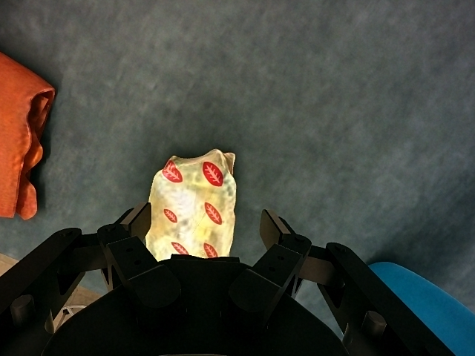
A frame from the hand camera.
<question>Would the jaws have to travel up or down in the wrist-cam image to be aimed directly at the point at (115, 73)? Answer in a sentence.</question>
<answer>To line up on the point at (115, 73), the camera view shows the gripper should go up.</answer>
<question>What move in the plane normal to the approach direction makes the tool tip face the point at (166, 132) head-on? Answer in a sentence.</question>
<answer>Before approaching the point at (166, 132), the arm must first move 0.036 meters to the left and 0.064 meters up.</answer>
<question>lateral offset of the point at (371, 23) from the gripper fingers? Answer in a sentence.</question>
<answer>The side-to-side move that centers the gripper on the point at (371, 23) is 0.132 meters to the right.</answer>
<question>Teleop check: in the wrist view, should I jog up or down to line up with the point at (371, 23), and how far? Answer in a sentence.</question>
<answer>Measured in the wrist cam image, the point at (371, 23)'s vertical distance from the end effector's aim line is 0.148 meters up.</answer>
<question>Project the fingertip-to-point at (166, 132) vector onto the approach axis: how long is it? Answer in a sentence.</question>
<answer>The forward distance from the fingertips along the approach axis to the point at (166, 132) is 0.033 meters.</answer>
